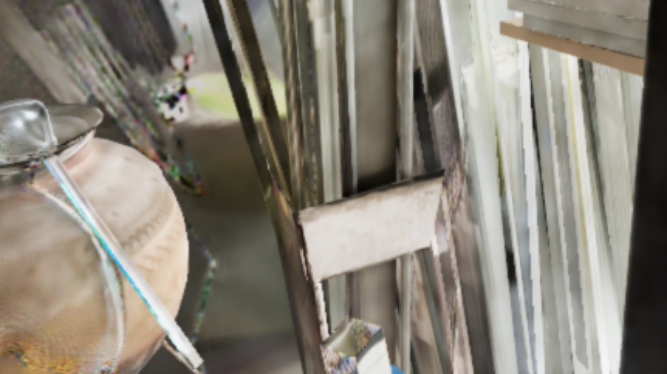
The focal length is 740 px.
Roughly how far is point column 407, row 112 from point column 118, row 373 in the actual scene? Report lengths in inches. Answer in JSON.
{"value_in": 21.8}
For the log: distance between point column 10, row 173 and point column 373, row 317? Report lengths in inches. Answer in JSON.
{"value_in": 25.4}
Could you check if point column 293, row 107 is closer to the camera than 20 in? Answer in JSON.
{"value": false}
Which is nearer to us in this shot, point column 407, row 85 or point column 53, row 227? Answer in JSON.
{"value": "point column 53, row 227"}
Say which is nearer to the lens: point column 407, row 112 or point column 10, row 173. Answer in JSON.
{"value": "point column 10, row 173"}
Point column 373, row 317 — depth? Report lengths in inches. Answer in JSON.
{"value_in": 49.8}
Estimate the distance from the camera to point column 118, row 373. Report lengths in inches. Answer in JSON.
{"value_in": 39.0}
